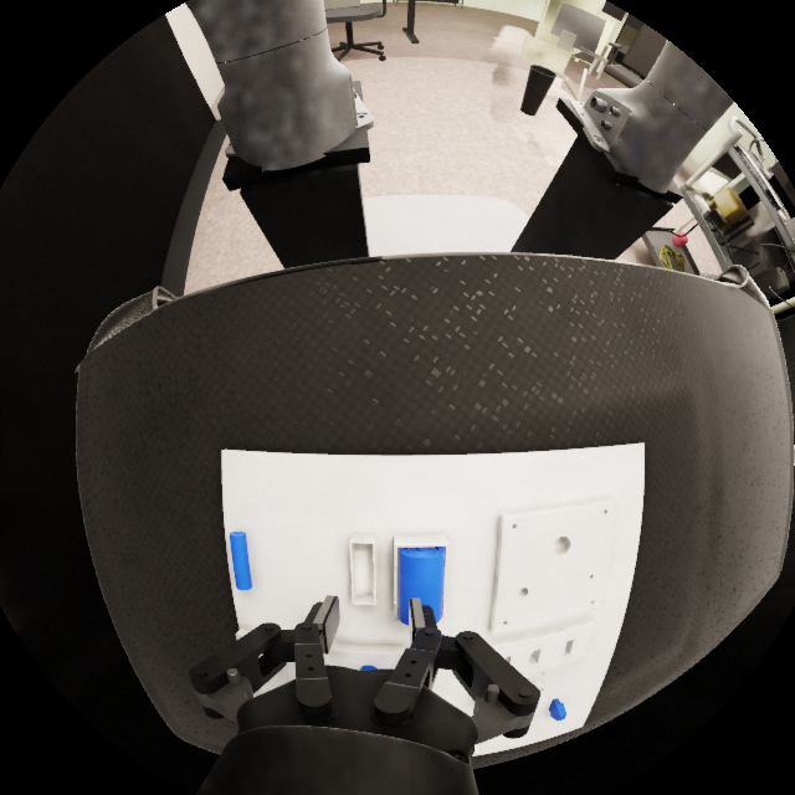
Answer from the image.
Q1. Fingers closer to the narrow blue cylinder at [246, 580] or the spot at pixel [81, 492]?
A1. the narrow blue cylinder at [246, 580]

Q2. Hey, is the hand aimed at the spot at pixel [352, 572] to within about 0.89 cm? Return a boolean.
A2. false

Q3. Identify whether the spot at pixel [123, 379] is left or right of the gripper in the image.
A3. left

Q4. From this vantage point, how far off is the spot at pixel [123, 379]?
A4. 23.8 cm

